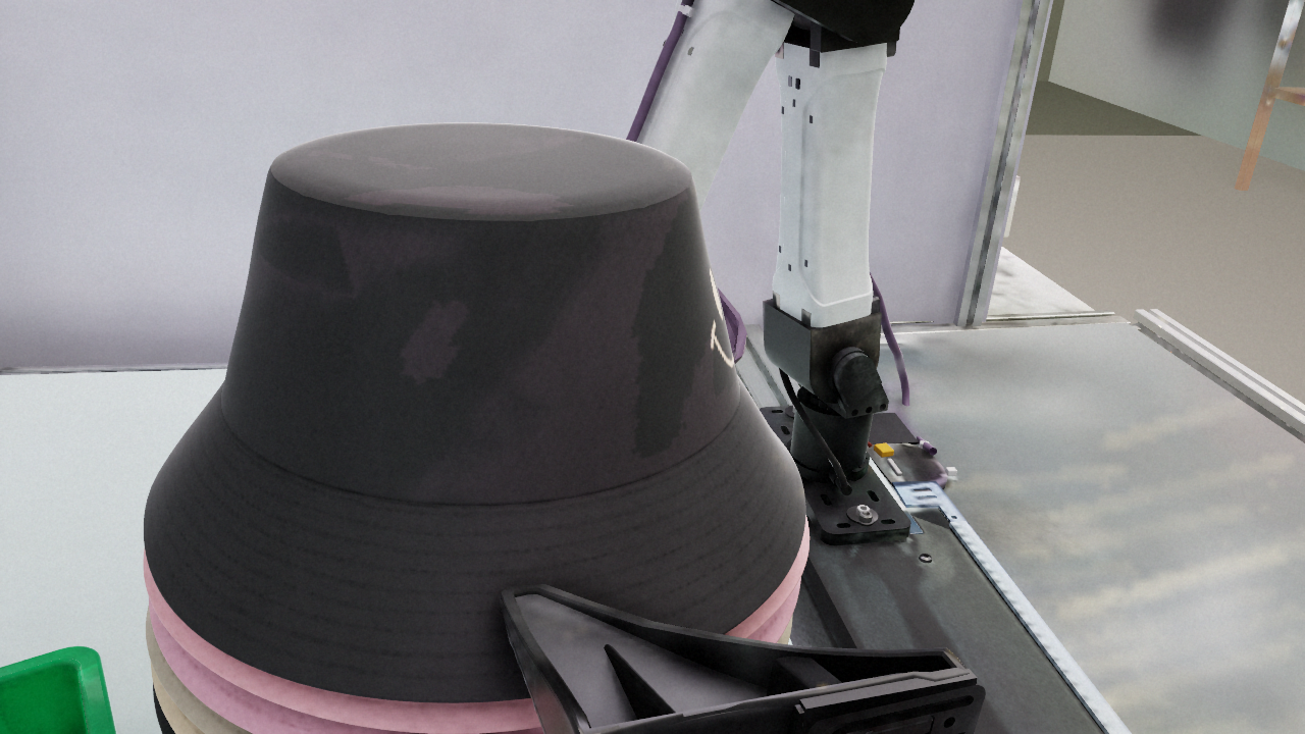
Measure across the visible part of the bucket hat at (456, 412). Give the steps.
Real size ≈ 19.1 cm
Edges: (201, 412), (760, 412)
Apparent size = 760 - 201 = 559 px
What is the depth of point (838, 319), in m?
0.73
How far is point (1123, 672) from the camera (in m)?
0.64
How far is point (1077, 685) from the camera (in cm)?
61.7
